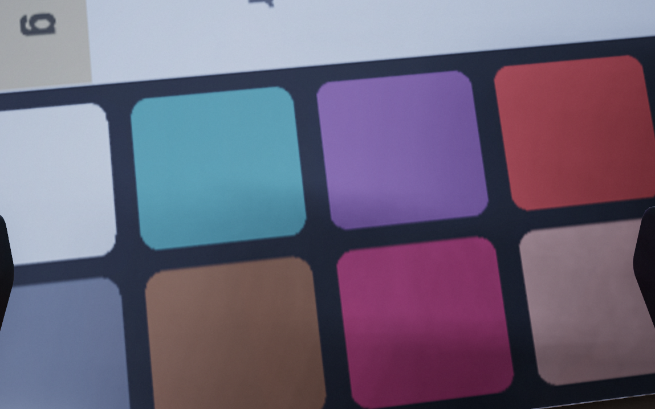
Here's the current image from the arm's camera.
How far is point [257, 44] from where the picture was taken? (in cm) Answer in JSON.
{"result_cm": 19.6}
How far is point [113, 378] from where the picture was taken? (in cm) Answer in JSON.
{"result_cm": 18.2}
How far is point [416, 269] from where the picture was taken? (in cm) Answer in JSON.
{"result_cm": 19.1}
